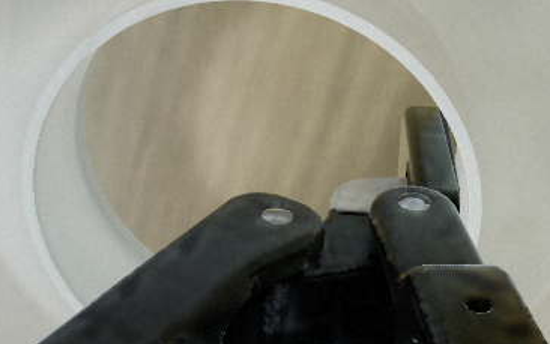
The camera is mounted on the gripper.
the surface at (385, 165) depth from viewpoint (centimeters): 19.6
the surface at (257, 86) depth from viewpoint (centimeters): 19.1
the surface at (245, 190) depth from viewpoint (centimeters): 20.2
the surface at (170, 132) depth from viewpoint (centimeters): 19.9
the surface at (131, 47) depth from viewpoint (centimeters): 19.1
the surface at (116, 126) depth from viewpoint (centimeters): 20.0
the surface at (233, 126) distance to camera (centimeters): 19.6
